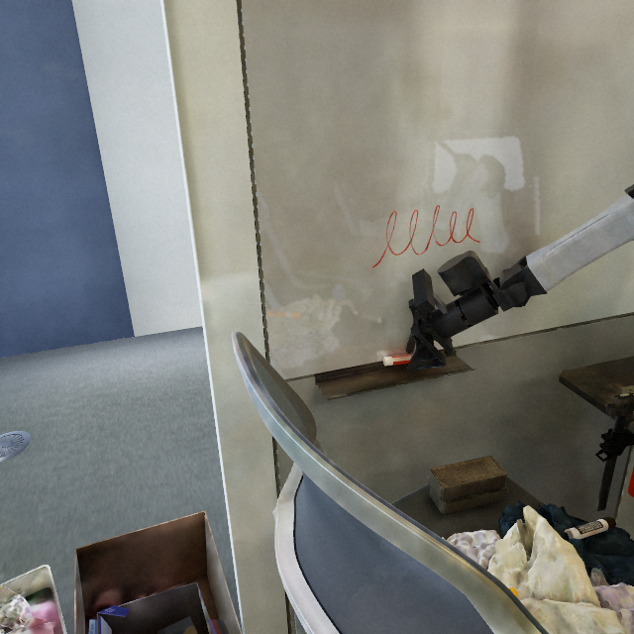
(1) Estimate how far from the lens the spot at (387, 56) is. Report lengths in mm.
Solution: roughly 892 millimetres
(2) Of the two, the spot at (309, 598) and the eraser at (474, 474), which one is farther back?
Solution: the eraser at (474, 474)
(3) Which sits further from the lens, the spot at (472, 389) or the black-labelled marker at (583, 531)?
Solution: the spot at (472, 389)
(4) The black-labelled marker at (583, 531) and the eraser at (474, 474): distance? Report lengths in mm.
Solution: roughly 190 millimetres
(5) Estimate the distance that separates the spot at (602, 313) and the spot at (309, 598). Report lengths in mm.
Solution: roughly 958 millimetres
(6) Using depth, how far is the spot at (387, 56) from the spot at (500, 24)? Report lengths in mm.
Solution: roughly 210 millimetres
